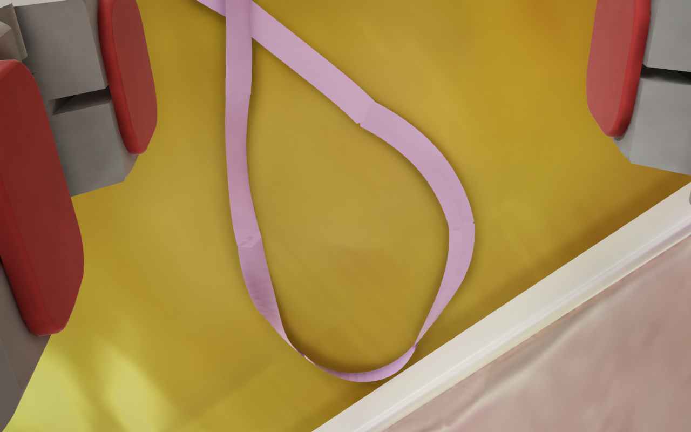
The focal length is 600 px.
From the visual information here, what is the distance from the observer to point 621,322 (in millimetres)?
216

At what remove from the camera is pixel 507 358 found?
222mm

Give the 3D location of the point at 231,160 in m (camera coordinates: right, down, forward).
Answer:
(-0.040, -0.019, 0.210)

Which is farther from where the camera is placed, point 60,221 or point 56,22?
point 56,22

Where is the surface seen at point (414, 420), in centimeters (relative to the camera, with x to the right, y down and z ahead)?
(2.7, 7.9, 23.2)

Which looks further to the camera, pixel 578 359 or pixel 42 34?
pixel 578 359

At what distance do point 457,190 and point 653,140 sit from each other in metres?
0.108

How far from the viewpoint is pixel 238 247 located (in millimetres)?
224

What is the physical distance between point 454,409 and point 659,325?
8.0 centimetres

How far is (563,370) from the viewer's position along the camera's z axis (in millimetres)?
224

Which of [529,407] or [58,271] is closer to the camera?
[58,271]

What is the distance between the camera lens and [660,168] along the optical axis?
0.367 ft

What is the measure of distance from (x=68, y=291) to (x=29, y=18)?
50mm

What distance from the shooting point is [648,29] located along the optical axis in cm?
10.6

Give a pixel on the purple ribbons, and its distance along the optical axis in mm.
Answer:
(244, 14), 196 mm

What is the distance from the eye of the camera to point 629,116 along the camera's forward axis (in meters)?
0.113

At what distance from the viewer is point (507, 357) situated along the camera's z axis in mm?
221
